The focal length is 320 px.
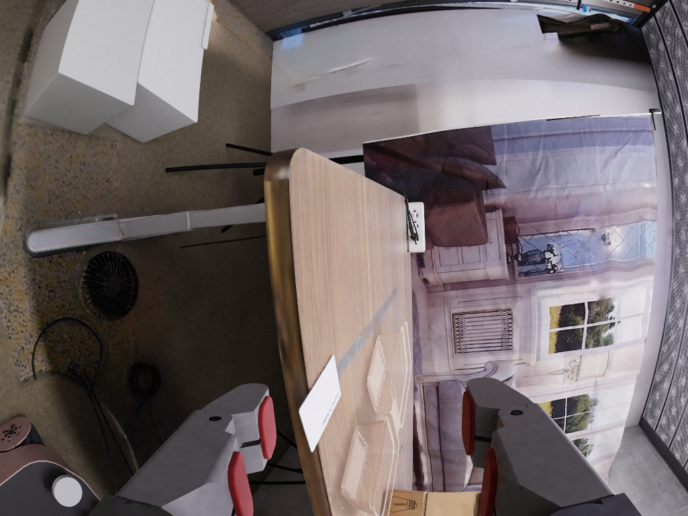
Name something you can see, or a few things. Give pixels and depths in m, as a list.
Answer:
- floor fan (105, 290): 0.739 m
- white card (311, 420): 0.247 m
- white box (84, 70): 0.450 m
- clear clamshell container (369, 439): 0.337 m

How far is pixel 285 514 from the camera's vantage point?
124.5 centimetres

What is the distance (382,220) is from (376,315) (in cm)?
16.9

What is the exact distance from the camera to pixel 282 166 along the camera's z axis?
236mm

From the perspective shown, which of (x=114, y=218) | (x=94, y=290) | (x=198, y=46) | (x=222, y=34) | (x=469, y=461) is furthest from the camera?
(x=222, y=34)

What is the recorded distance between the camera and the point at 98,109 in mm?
579

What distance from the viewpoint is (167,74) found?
693mm

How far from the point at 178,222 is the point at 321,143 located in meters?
1.15

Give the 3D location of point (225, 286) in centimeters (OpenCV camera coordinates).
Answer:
(-55.4, 13.1, 141.4)

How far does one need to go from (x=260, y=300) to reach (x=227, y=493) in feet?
5.48

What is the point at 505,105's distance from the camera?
1.39 m

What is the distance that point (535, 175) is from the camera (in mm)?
777

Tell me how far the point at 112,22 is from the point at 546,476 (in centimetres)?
98.2

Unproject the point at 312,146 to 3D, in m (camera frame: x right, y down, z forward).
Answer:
(-0.185, -0.627, 1.714)

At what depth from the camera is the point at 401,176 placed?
919mm

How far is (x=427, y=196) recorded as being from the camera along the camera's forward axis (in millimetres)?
913

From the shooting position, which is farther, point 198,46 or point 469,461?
point 469,461

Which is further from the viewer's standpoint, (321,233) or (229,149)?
(229,149)
